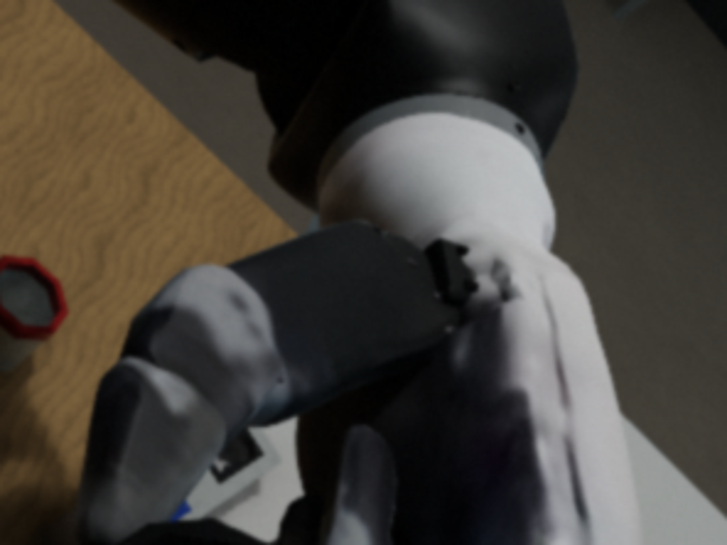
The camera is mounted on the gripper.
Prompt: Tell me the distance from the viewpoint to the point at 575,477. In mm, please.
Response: 224 mm

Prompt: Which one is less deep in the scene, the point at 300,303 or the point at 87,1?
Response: the point at 300,303

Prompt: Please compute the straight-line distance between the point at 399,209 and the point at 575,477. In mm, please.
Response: 86 mm

